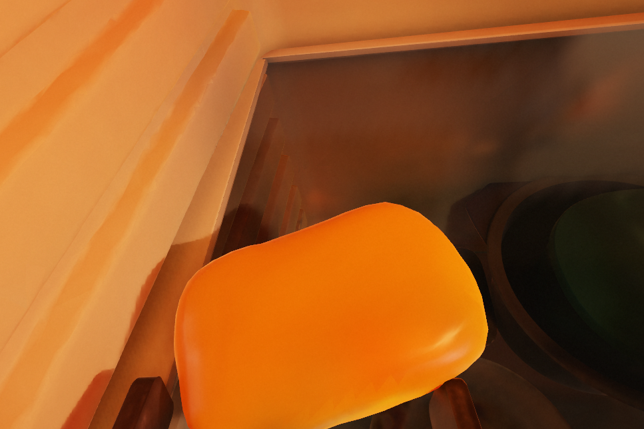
Robot, how far forward along the tool axis is the spot at pixel [366, 46] from your fingertips? I need it in millimetres. Reply in plain English.
=> About 223 mm along the axis.
how far to the spot at pixel [377, 5] from the fingertips
I need it in millimetres. Reply in plain English.
=> 254 mm, roughly.
The spot at pixel [366, 46], left of the hand or right of it? Reply in plain English.
=> That's right.
